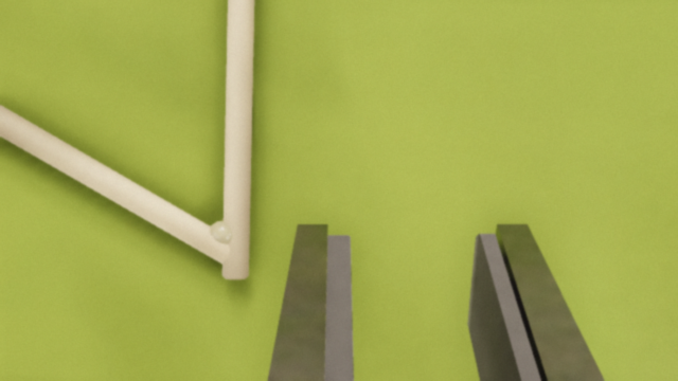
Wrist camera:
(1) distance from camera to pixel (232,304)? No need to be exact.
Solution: 0.13 m, roughly.
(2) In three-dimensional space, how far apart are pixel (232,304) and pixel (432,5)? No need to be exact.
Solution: Estimated: 0.07 m.
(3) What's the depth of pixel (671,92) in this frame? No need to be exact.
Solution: 0.13 m, roughly.
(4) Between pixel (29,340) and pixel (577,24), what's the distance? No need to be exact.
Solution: It's about 0.12 m.
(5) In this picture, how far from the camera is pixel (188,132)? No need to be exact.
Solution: 0.13 m or so.
